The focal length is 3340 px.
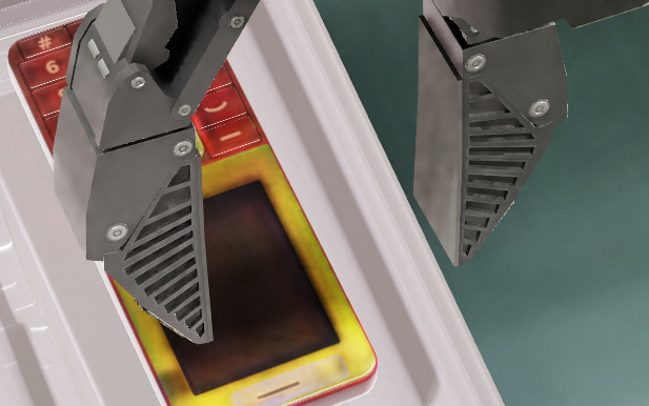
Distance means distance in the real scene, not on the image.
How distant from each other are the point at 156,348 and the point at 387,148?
149 mm

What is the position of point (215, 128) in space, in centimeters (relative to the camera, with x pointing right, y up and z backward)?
(-2.9, 2.0, -89.5)

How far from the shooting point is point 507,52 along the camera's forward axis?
2.608ft

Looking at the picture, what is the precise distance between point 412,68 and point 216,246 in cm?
14.5

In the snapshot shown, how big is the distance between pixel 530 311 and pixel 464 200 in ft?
0.451

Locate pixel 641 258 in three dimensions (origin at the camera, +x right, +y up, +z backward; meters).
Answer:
(0.092, -0.016, -0.967)

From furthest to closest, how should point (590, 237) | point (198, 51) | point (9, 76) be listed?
point (590, 237)
point (9, 76)
point (198, 51)

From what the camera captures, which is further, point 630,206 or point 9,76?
point 630,206

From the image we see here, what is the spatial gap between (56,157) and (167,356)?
0.085 meters

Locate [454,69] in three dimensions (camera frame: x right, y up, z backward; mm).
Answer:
(31, 32, -798)

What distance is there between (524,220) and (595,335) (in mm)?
43

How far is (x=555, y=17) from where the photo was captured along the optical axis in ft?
2.122

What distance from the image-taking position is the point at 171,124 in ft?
2.522

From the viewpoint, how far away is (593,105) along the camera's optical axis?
3.262 feet

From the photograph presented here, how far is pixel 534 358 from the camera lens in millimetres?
949

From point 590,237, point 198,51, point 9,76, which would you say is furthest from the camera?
point 590,237

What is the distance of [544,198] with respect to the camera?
38.46 inches

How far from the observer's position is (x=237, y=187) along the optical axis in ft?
2.906

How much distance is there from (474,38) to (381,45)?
0.713 ft

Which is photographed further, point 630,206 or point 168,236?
point 630,206

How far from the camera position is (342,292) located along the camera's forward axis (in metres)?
0.870

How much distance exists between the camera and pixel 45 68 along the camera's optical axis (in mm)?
904

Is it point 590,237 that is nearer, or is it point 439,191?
point 439,191
